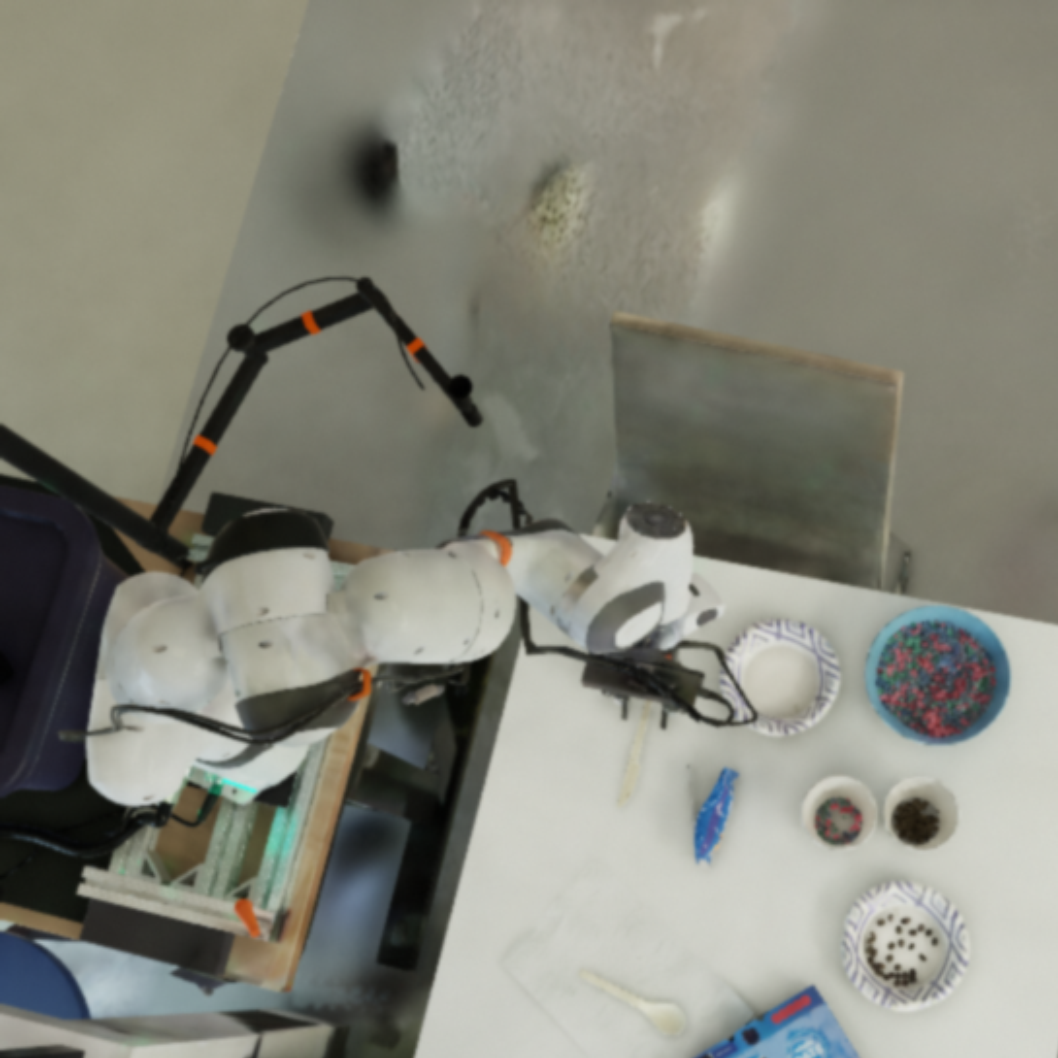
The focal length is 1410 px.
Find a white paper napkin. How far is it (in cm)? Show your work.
Pixel: (552, 952)
Edge pixels: (582, 1048), (684, 943)
Span in the image = sqrt((684 - 582)^2 + (1048 - 943)^2) = 146 px
True span ≈ 17.9 cm
Depth = focal length * true span / span in the image = 1410 * 17.9 / 146 = 172.9 cm
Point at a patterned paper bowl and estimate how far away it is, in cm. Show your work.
Pixel: (940, 985)
Edge pixels: (905, 881), (905, 1011)
Span in the image = 1011 - 881 = 130 px
True span ≈ 15.2 cm
Depth = focal length * true span / span in the image = 1410 * 15.2 / 130 = 164.9 cm
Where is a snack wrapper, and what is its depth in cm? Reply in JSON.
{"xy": [713, 826], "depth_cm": 175.7}
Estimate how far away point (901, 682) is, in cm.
176.2
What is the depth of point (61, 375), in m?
2.948
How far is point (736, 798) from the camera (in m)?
1.798
